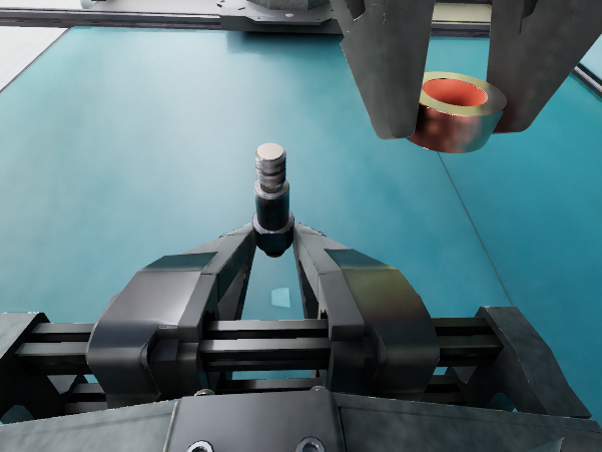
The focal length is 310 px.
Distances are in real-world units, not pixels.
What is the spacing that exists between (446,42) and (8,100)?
57.3cm

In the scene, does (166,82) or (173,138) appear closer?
(173,138)

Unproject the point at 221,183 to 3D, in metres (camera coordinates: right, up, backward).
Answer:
(-0.069, 0.036, -0.264)

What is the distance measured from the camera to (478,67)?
423mm

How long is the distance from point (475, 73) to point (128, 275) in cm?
46.7

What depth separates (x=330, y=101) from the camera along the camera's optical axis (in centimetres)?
35.3

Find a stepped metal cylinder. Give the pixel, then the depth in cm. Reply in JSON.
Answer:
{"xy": [274, 187], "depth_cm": 12.2}

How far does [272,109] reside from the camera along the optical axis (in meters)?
0.338

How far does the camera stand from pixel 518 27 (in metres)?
0.077

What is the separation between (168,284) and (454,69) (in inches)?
18.38

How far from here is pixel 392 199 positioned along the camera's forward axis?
262 millimetres

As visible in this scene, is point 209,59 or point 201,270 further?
point 209,59

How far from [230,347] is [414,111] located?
2.95 inches

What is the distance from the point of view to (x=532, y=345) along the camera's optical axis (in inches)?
3.28

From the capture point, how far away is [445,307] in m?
0.204

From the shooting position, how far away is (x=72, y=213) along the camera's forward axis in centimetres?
23.6

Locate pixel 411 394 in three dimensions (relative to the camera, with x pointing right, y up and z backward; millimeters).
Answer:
(30, -46, -85)

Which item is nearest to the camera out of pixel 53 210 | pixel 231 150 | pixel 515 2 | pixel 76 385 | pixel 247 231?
pixel 515 2
